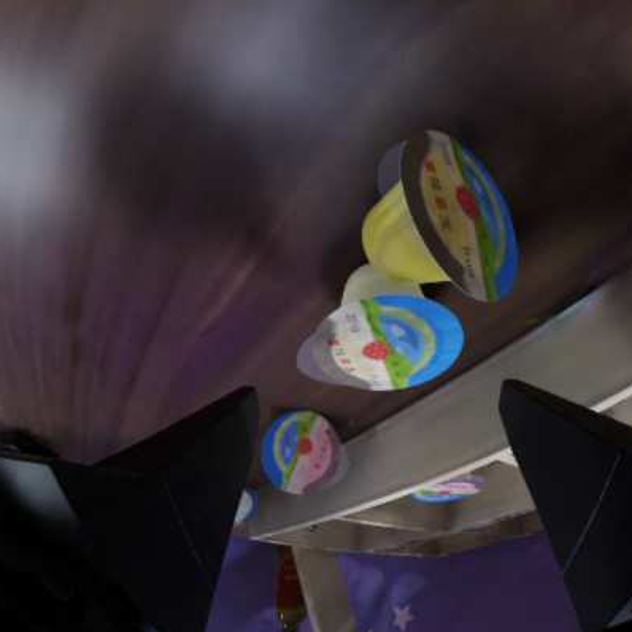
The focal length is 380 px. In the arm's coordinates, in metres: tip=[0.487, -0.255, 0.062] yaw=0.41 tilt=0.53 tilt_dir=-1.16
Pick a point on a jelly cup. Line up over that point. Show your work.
Jelly cup: pixel (396, 331)
Going straight down, the gripper lands at: (377, 346)
Error right in the image: about 0.005 m
Error up in the image: about 0.007 m
Image right, in the arm's axes = (cos(yaw), sin(yaw)) = (cos(0.41), sin(0.41)) = (0.917, 0.399)
Image up, in the arm's axes = (-sin(yaw), cos(yaw)) = (-0.399, 0.917)
Move = error right * image right + error up * image up = 0.005 * (0.917, 0.399) + 0.007 * (-0.399, 0.917) = (0.002, 0.008) m
Goal = tip + move = (0.487, -0.255) + (0.002, 0.008) = (0.489, -0.247) m
Length of the move = sqrt(0.002^2 + 0.008^2) = 0.008 m
Lined up before the move (within 0.02 m)? 0.008 < 0.02, so yes
